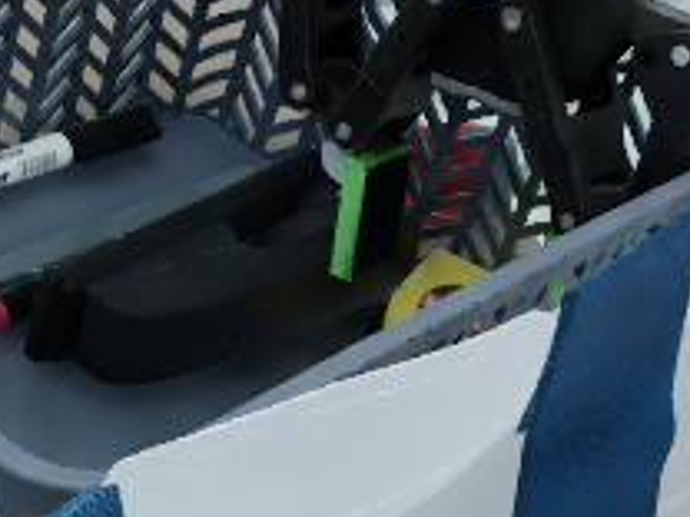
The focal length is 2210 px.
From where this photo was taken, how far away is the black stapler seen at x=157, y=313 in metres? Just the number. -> 0.613
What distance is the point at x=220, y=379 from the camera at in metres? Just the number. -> 0.645
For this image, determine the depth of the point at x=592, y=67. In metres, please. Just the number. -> 0.583
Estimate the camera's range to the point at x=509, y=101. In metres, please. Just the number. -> 0.597
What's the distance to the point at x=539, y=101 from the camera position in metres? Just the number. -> 0.584
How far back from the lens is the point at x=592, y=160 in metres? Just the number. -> 0.593
